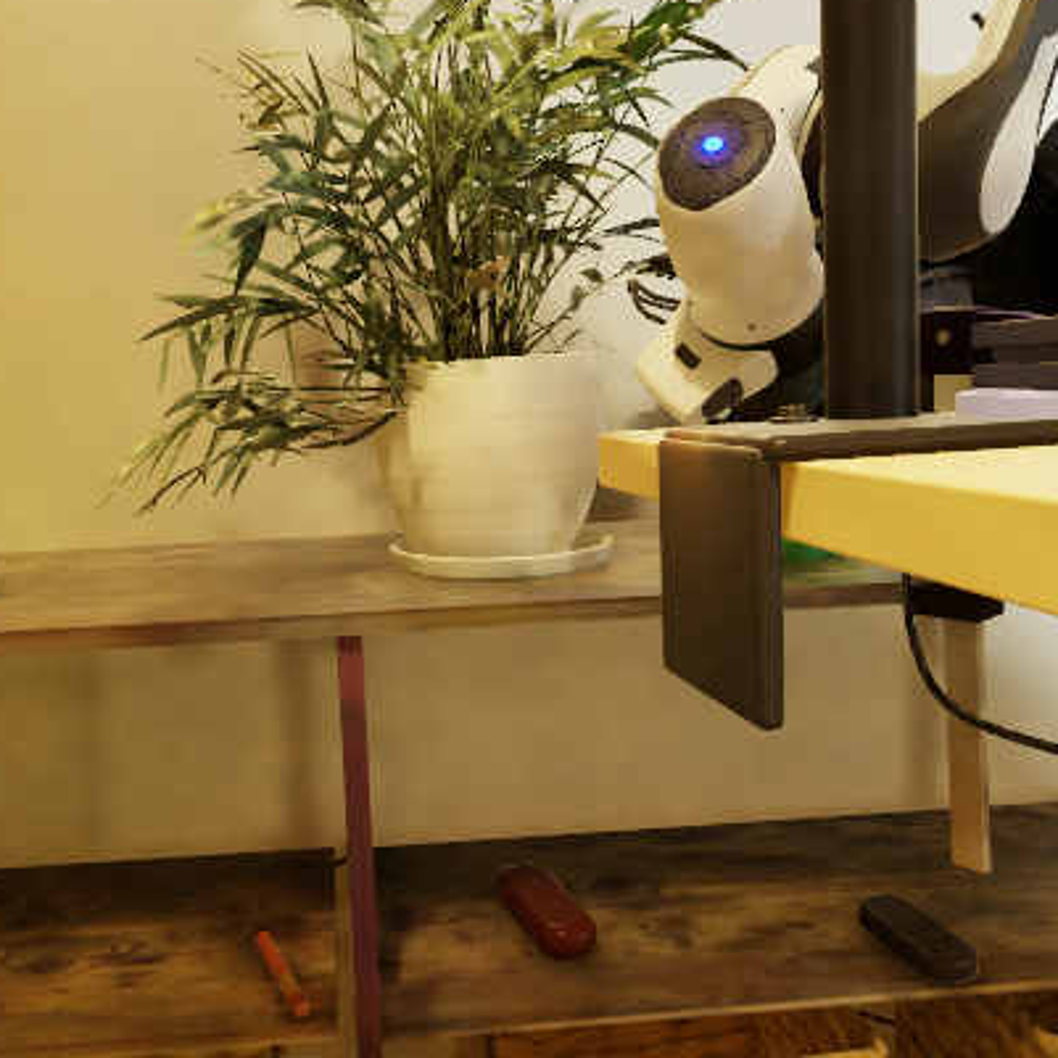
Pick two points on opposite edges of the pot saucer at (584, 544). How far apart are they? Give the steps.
Actual size ~ 16.1 cm
Edges: (396, 563), (609, 553)
Size in the image = sqrt((609 - 396)**2 + (563 - 553)**2) = 213 px
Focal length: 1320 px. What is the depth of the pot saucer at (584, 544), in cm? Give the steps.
Distance = focal length * actual size / size in the image = 1320 * 16.1 / 213 = 99.8 cm
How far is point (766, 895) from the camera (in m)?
1.13
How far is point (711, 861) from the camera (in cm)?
120.5
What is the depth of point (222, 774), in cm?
127.0
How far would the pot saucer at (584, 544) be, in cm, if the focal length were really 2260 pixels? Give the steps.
Distance = focal length * actual size / size in the image = 2260 * 16.1 / 213 = 170.8 cm
